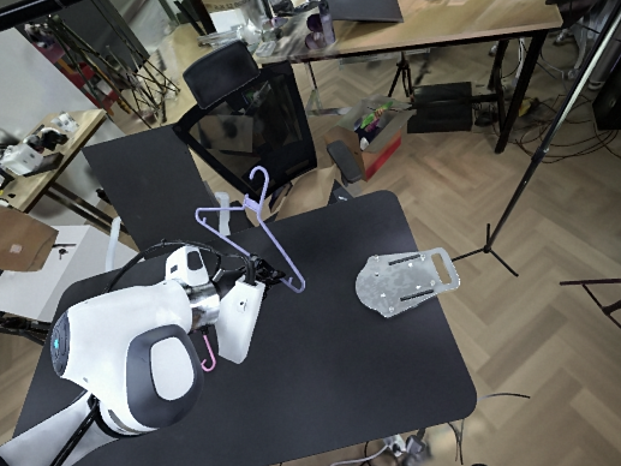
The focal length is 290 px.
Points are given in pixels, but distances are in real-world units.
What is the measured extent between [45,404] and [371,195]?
1.22 m

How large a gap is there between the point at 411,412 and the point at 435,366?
119 millimetres

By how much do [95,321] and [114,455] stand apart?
741 millimetres

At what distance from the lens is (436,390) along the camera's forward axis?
2.185ft

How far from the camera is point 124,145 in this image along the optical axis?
4.123 ft

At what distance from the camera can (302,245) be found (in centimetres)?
99.3

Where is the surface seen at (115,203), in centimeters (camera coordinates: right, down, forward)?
(-85.2, -13.0, 137.7)

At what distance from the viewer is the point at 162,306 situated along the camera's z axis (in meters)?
0.40

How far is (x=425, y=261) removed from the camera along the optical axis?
0.81m

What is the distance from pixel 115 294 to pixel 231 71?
938 mm

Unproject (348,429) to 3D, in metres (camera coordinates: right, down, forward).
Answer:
(0.095, 0.466, 0.685)

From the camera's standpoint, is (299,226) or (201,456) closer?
(201,456)

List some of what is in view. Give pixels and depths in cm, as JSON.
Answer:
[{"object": "black pole", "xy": [1, 18], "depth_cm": 43.8}, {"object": "purple hanger", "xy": [252, 207], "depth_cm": 65.2}, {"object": "silver metal plate", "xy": [424, 272], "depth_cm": 79.7}]

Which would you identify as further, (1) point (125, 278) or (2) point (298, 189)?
(2) point (298, 189)

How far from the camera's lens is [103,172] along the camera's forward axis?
1.32 metres

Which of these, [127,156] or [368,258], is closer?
[368,258]

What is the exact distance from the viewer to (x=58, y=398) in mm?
971

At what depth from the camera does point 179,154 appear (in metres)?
1.24
